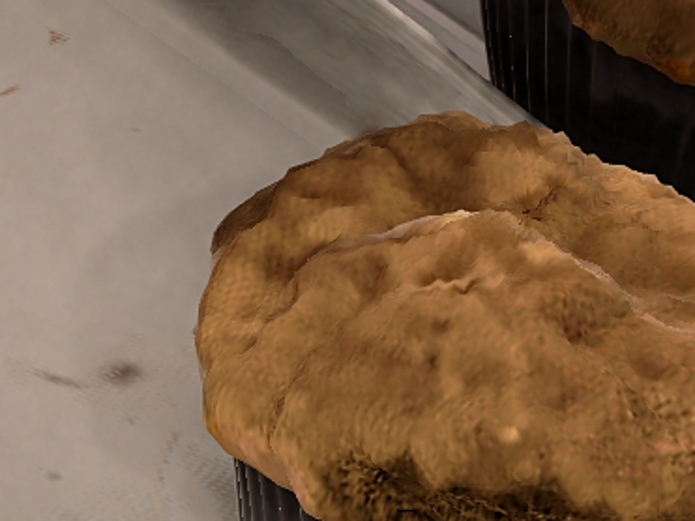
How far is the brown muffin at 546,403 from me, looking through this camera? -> 47.9 cm
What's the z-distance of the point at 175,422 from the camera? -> 55.2 cm
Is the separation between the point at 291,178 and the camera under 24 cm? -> no
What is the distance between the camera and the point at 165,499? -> 53.5 cm
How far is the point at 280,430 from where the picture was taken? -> 48.3 cm
